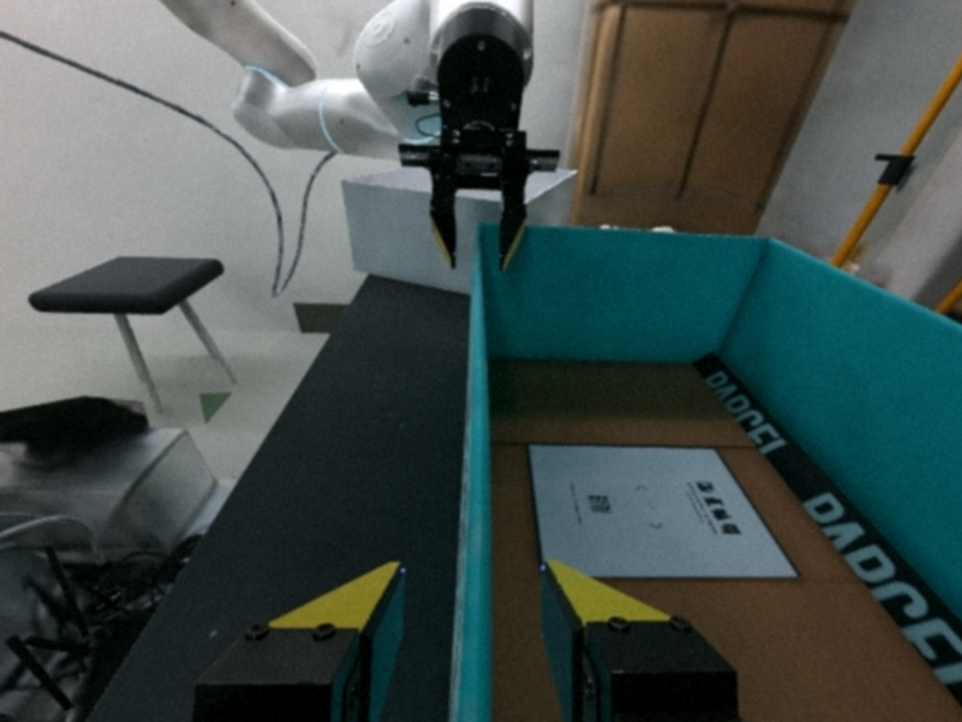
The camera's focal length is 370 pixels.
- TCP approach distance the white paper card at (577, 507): 6.7 inches.
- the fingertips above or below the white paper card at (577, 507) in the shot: Below.
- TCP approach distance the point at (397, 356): 13.0 inches.
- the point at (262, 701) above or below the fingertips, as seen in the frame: Below.
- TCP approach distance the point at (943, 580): 4.4 inches.
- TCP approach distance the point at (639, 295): 10.7 inches.
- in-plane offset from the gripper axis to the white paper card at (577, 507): Right: 3.0 inches; down: 0.9 inches.
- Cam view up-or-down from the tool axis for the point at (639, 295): Up.
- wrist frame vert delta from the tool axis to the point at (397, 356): Up: 4.2 inches.
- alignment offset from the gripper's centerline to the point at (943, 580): Right: 11.1 inches; down: 2.1 inches.
